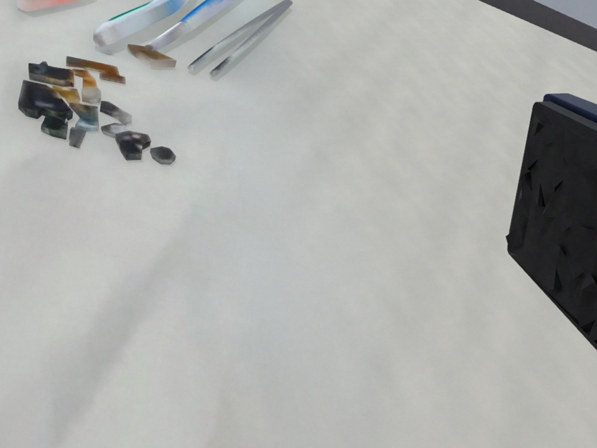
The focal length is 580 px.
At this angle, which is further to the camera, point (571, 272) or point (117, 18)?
point (117, 18)

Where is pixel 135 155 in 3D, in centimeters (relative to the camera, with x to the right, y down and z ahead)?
(-6.8, -2.9, 24.1)

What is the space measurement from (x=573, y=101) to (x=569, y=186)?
1.4 centimetres

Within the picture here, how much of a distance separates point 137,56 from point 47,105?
0.215ft

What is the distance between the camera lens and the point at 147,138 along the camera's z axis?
25.0 centimetres

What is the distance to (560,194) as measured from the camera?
0.082 meters

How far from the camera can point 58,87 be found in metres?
0.256

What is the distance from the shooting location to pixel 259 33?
34.3 cm

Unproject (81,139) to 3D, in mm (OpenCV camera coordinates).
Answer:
(-90, -35, 238)

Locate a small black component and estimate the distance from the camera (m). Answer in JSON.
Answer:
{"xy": [28, 101], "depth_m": 0.239}

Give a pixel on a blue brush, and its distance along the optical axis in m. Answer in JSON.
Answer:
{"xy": [167, 37], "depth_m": 0.304}

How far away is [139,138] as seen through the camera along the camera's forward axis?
249 millimetres

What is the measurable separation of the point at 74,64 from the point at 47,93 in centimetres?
3.0

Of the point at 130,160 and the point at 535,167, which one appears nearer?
the point at 535,167

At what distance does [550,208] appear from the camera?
0.276 feet

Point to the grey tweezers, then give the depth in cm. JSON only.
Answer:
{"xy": [276, 9], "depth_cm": 37.2}

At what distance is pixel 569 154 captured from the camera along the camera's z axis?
79 mm

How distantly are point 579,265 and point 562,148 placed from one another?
0.016 meters

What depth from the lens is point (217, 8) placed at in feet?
1.129

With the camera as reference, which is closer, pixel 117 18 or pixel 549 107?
pixel 549 107
